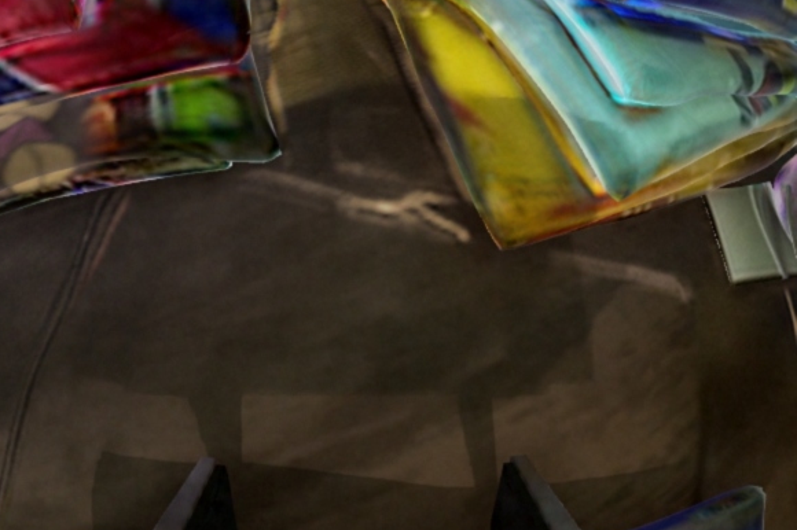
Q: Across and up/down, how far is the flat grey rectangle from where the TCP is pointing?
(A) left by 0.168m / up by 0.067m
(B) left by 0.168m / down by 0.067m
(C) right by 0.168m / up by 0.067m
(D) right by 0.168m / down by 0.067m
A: C
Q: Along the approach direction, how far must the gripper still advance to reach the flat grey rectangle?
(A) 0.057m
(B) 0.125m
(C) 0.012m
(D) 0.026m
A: A
